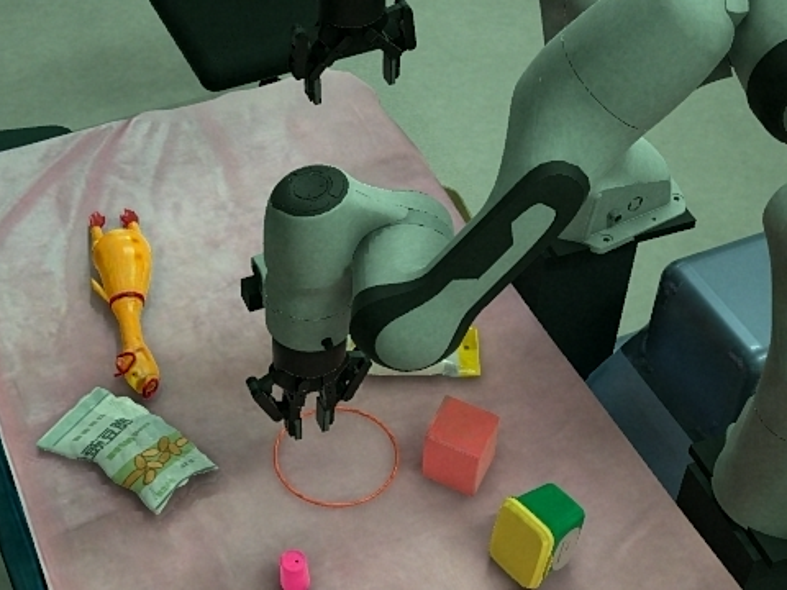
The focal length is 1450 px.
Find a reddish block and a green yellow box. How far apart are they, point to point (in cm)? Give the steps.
Reddish block: pixel (461, 464), depth ≈ 160.5 cm
Green yellow box: pixel (536, 523), depth ≈ 149.5 cm
Offset across the image ≈ 7.9 cm
Depth offset = 160.5 - 149.5 = 11.0 cm
Distance = √(offset across the image² + depth offset²) = √(7.9² + 11.0²) = 13.5 cm
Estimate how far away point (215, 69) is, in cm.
262.4
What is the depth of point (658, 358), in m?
1.924
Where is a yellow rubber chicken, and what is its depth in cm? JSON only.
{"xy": [125, 271], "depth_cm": 182.8}
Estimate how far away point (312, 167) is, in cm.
132.6
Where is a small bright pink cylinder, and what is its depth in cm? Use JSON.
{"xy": [292, 574], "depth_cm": 152.2}
